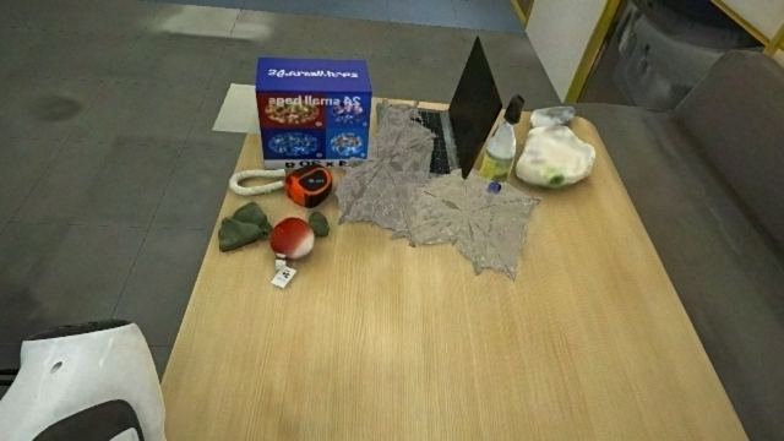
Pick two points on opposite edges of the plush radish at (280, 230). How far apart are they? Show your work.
True span ≈ 20.2 cm
Endpoints: (220, 224), (325, 236)
Apparent span = √((325 − 220)² + (236 − 224)²) = 106 px
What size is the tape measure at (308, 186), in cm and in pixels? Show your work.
True span ≈ 10.0 cm
Endpoints: (287, 197), (330, 176)
Apparent span = √((330 − 287)² + (197 − 176)²) = 48 px
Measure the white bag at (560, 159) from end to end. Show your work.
True span ≈ 17.1 cm
Endpoints: (524, 147), (591, 170)
Apparent span = √((591 − 524)² + (170 − 147)²) = 71 px
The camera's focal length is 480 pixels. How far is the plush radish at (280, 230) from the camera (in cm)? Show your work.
Depth = focal length × true span ÷ apparent span = 480 × 20.2 ÷ 106 = 91.5 cm
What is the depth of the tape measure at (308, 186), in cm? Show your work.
Depth = focal length × true span ÷ apparent span = 480 × 10.0 ÷ 48 = 100.0 cm
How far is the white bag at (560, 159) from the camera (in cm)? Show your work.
Depth = focal length × true span ÷ apparent span = 480 × 17.1 ÷ 71 = 115.6 cm
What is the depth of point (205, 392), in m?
0.713
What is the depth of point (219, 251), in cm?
89.4
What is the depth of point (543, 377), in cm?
78.7
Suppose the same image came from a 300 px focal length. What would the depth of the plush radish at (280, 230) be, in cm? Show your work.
Depth = focal length × true span ÷ apparent span = 300 × 20.2 ÷ 106 = 57.2 cm
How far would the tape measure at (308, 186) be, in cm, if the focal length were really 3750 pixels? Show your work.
Depth = focal length × true span ÷ apparent span = 3750 × 10.0 ÷ 48 = 781.2 cm
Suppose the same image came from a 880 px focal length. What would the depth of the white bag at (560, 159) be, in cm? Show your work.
Depth = focal length × true span ÷ apparent span = 880 × 17.1 ÷ 71 = 211.9 cm
